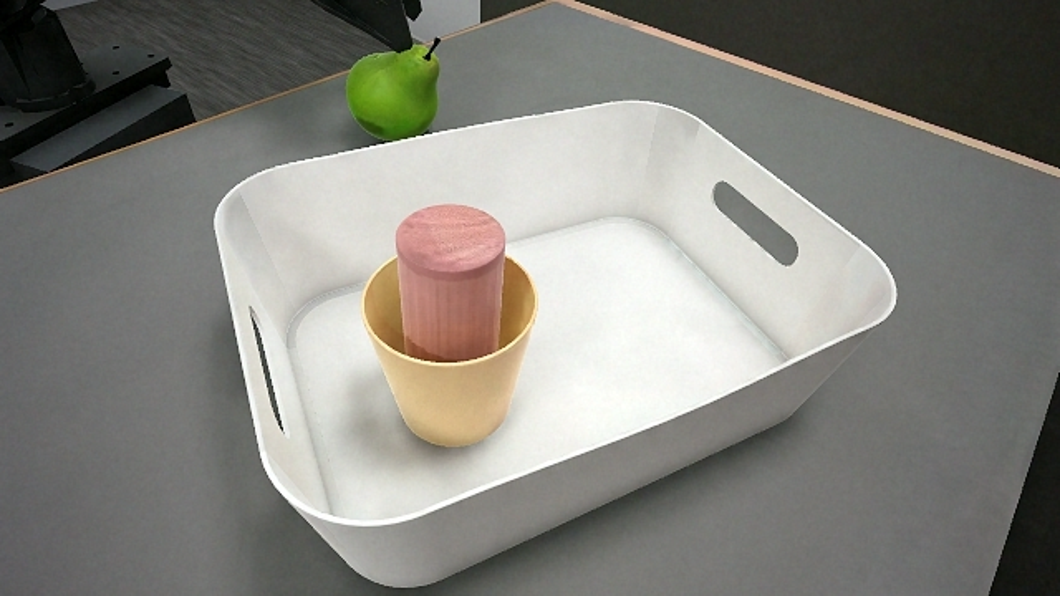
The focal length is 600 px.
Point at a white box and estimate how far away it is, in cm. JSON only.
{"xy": [638, 360], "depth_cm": 34.2}
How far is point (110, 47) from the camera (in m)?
0.56
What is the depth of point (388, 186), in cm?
34.4
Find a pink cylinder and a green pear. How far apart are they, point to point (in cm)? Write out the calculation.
Pink cylinder: at (446, 272), depth ≈ 22.6 cm
Green pear: at (403, 78), depth ≈ 43.9 cm
Difference in the image plane ≈ 16.3 cm
Depth difference = 43.9 - 22.6 = 21.3 cm
Distance = sqrt(difference in the image plane^2 + depth difference^2) = sqrt(16.3^2 + 21.3^2) = 26.8 cm
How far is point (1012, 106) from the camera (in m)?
0.67
